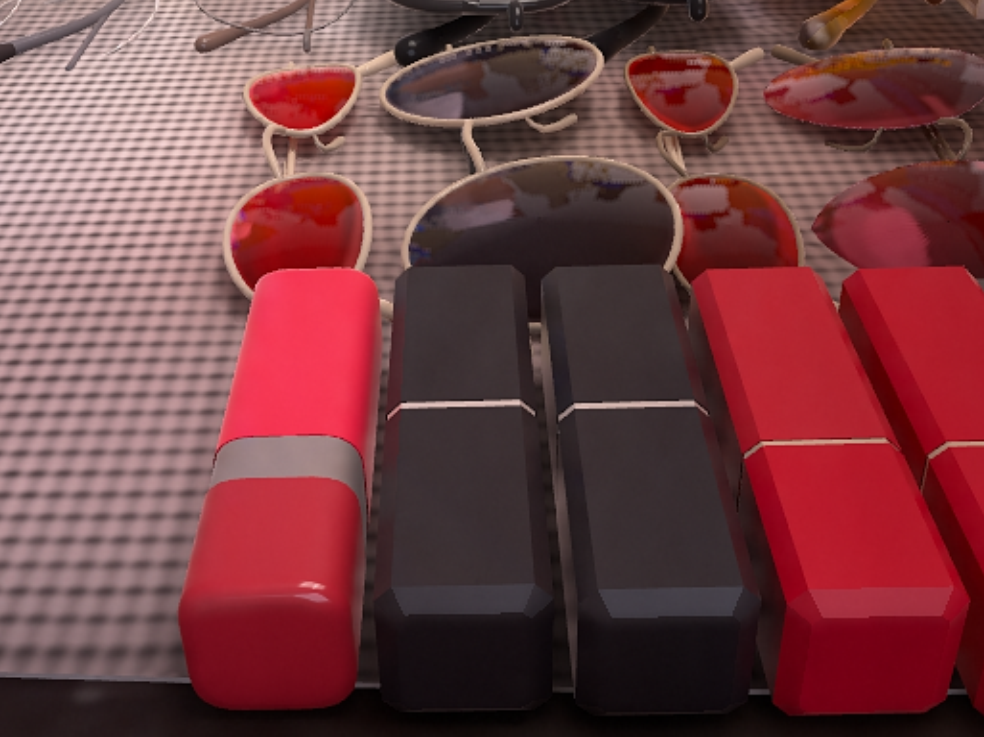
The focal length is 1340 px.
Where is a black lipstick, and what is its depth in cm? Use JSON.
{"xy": [693, 653], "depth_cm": 15.4}
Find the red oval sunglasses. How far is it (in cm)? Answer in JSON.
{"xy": [731, 213], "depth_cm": 25.2}
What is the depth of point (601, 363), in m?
0.19
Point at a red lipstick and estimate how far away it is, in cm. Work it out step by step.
Location: (261, 521)
Endpoints: (271, 437), (271, 709)
Span in pixels = 709 − 437 = 272 px
Actual span ≈ 3.5 cm
Distance = focal length × actual span / span in pixels = 1340 × 3.5 / 272 = 17.2 cm
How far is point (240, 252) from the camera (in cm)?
24.8
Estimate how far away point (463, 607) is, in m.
0.15
